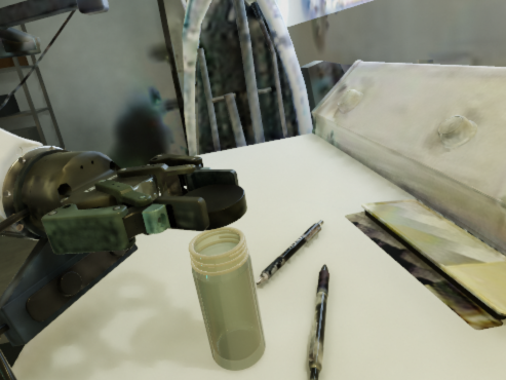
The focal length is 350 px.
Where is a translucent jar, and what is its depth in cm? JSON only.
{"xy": [222, 294], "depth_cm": 25.3}
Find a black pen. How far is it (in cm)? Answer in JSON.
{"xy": [294, 250], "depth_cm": 41.1}
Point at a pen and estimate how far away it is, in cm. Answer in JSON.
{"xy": [319, 316], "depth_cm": 30.5}
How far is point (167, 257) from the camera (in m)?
0.458
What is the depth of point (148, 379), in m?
0.286
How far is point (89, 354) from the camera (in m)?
0.321
